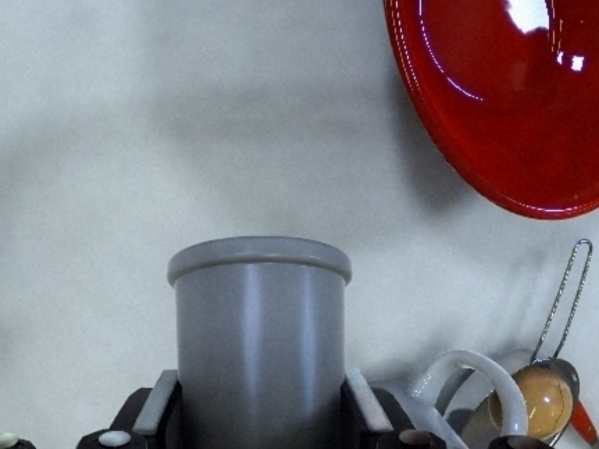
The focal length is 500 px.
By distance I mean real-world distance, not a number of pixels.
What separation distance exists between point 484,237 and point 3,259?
225 mm

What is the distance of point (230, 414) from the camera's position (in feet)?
0.30

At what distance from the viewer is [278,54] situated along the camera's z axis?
0.620 feet

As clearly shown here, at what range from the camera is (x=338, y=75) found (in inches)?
7.80

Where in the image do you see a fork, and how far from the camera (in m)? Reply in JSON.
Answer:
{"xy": [588, 431], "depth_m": 0.315}

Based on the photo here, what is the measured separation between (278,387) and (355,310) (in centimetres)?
14.1

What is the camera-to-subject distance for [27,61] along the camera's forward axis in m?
0.16

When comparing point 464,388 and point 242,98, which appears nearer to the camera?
point 242,98

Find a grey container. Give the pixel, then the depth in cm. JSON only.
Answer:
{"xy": [266, 292], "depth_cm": 10.0}

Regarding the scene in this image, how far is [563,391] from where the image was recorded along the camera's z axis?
0.24 meters

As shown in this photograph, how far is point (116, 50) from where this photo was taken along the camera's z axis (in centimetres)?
17.0

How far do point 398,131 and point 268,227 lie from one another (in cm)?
7.0

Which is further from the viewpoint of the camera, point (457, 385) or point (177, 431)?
point (457, 385)

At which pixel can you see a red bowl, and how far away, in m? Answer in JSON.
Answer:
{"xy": [488, 31], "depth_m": 0.207}

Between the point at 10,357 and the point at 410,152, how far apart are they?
20.2 cm

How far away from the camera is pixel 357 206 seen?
21.7cm

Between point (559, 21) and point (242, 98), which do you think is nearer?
point (242, 98)

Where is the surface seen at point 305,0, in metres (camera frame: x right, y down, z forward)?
(0.003, -0.090, 0.186)

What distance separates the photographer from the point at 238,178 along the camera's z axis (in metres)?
0.20

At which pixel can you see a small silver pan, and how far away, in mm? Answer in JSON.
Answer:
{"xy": [510, 364], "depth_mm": 254}

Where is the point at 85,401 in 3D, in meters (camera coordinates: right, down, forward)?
(-0.099, 0.081, 0.205)
